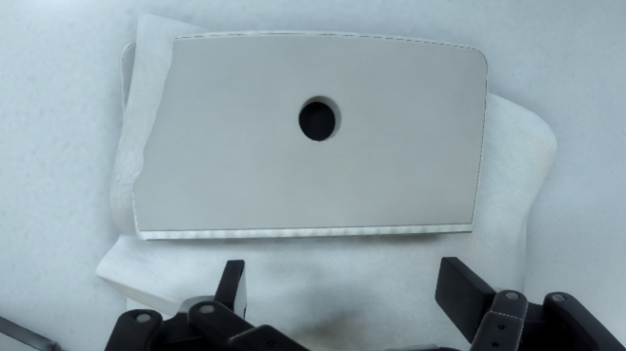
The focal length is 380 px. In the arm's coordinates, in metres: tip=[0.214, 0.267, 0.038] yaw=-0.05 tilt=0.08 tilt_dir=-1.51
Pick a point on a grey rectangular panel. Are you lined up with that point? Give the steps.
Grey rectangular panel: pixel (320, 132)
Where the gripper would land: (329, 234)
Offset right in the picture ≈ -0.007 m
Offset up in the picture ≈ 0.054 m
Picture right, in the arm's axes = (cos(yaw), sin(yaw)) = (cos(-0.05), sin(-0.05)) = (0.999, -0.050)
Picture up, in the arm's axes = (-sin(yaw), cos(yaw)) = (0.050, 0.999)
Move = offset right * picture right + offset up * picture up = -0.007 * (0.999, -0.050) + 0.054 * (0.050, 0.999) = (-0.004, 0.054) m
Target = tip + move = (0.214, 0.267) + (-0.004, 0.054) = (0.210, 0.321) m
Length of the move = sqrt((-0.004)^2 + 0.054^2) = 0.054 m
Lined up (within 0.02 m)? 0.054 >= 0.02, so no
